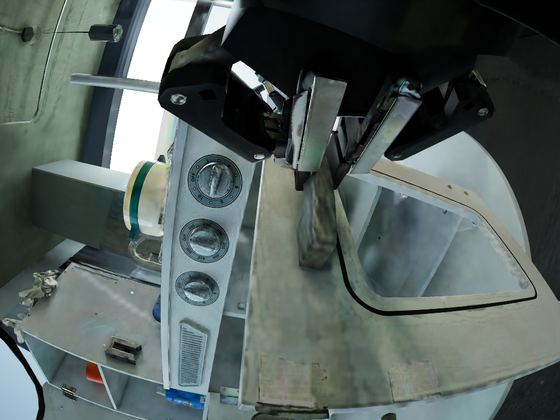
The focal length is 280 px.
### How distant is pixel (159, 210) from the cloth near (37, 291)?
Around 462mm.

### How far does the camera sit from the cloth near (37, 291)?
Around 467mm.

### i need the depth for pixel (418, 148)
Around 118mm.

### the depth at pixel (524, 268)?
Around 190mm.

